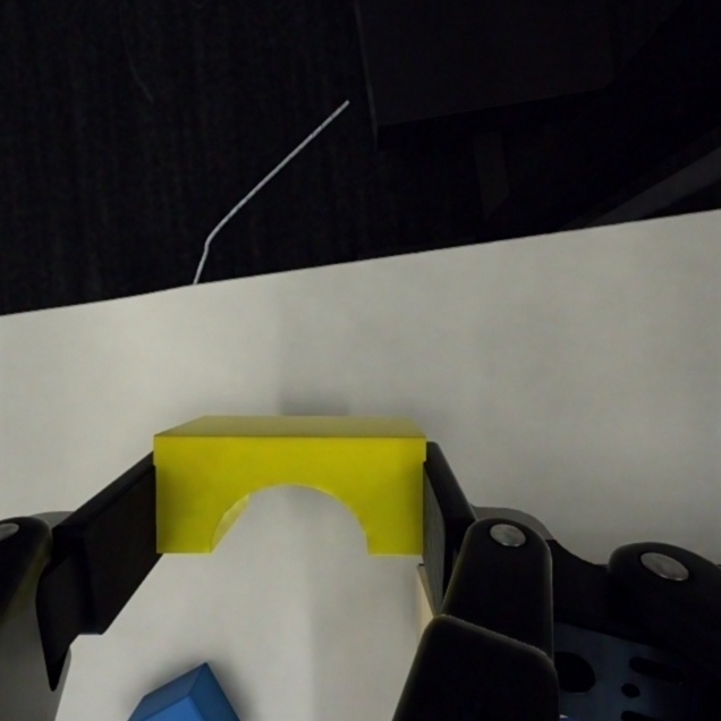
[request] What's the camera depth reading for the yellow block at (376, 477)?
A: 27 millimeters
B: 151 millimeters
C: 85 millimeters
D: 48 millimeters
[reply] C
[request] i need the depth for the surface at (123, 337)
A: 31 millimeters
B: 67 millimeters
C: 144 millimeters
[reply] C
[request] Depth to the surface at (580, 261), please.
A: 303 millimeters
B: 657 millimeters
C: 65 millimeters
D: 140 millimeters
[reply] D
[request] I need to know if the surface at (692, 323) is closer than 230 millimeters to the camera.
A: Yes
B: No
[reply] A
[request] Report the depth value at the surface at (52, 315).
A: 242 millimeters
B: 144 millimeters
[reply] B
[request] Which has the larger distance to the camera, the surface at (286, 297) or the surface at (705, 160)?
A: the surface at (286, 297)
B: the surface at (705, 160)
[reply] B
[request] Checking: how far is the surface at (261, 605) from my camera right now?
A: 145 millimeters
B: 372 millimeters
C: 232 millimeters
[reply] A
